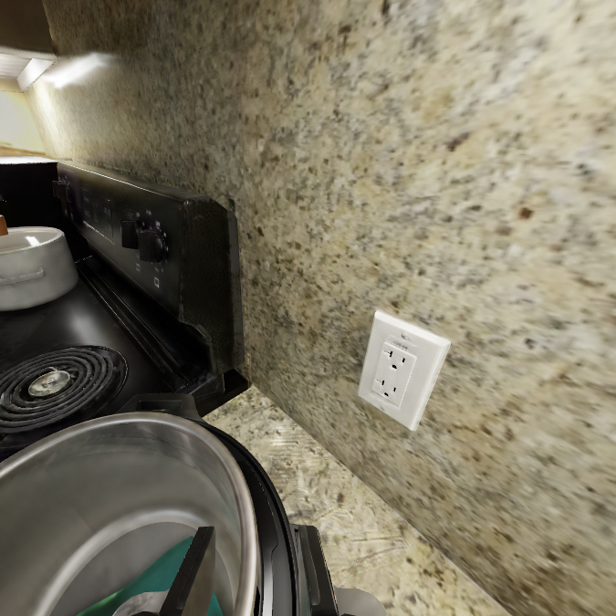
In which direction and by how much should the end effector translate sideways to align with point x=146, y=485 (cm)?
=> It's 11.5 cm to the left.
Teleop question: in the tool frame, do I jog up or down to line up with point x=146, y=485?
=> In the gripper's own frame, the vertical direction toward point x=146, y=485 is down.
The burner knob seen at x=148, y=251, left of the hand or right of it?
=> My answer: left.
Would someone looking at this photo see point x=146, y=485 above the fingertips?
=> Yes.
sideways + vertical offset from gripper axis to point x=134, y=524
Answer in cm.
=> Shift 13.0 cm to the left and 9.2 cm down.
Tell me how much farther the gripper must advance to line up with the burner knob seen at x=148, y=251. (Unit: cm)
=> Roughly 25.4 cm.
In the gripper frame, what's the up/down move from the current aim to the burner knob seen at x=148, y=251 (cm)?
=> Jog 21.4 cm up.
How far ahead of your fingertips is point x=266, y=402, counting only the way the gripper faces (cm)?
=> 41.4 cm more.
